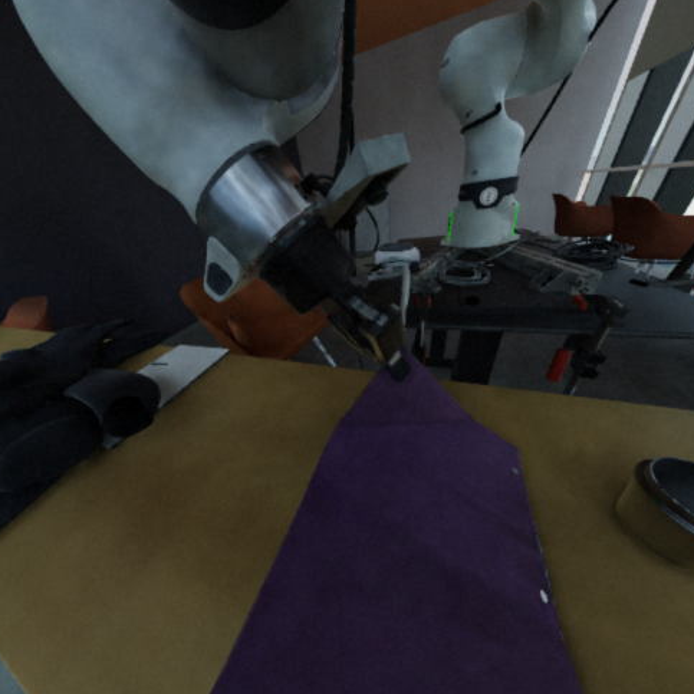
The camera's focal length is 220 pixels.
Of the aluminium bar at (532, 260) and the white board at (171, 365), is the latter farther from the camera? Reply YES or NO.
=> YES
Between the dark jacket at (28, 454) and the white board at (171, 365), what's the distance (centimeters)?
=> 27.4 centimeters
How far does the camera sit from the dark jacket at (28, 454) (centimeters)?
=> 34.2 centimeters
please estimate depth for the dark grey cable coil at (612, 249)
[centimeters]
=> 53.0 centimeters
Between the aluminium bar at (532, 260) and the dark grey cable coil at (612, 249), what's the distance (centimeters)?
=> 23.8 centimeters
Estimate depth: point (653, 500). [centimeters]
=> 20.3 centimeters
